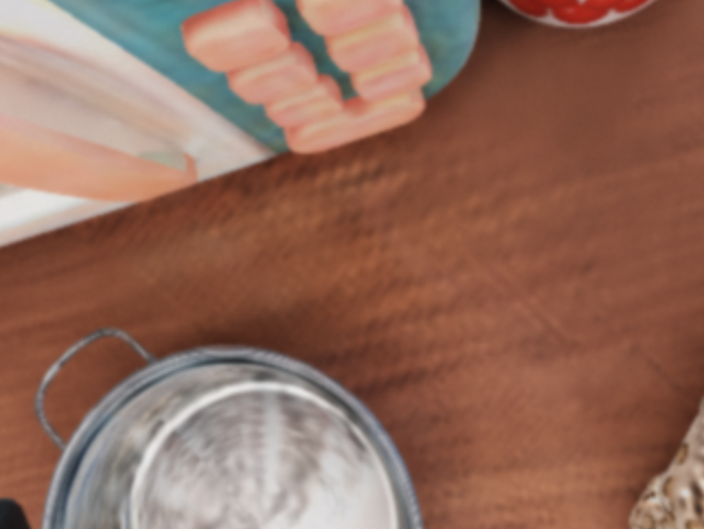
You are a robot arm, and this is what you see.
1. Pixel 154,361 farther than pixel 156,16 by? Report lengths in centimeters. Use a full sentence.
The additional distance from the camera to pixel 154,361, beyond pixel 156,16, is 8.7 cm.
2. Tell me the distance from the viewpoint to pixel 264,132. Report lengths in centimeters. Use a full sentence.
The distance from the camera to pixel 264,132 is 22.2 cm.
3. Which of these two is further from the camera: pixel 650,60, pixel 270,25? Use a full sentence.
Between pixel 650,60 and pixel 270,25, the object deeper in the scene is pixel 650,60.
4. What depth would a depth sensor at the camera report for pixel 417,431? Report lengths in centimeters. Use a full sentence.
Looking through the camera, pixel 417,431 is about 24.3 cm away.
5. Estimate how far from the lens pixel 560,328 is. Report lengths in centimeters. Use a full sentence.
From where the picture was taken, pixel 560,328 is about 23.7 cm away.
